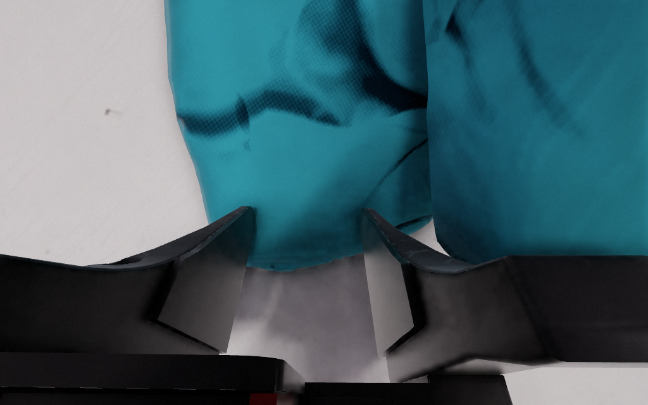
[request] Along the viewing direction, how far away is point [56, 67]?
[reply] roughly 0.161 meters
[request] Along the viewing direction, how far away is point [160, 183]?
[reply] roughly 0.162 meters
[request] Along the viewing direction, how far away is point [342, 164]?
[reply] roughly 0.157 meters
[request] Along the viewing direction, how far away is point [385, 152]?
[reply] roughly 0.156 meters
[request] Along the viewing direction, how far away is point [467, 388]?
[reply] roughly 0.069 meters
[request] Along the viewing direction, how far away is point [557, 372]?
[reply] roughly 0.166 meters
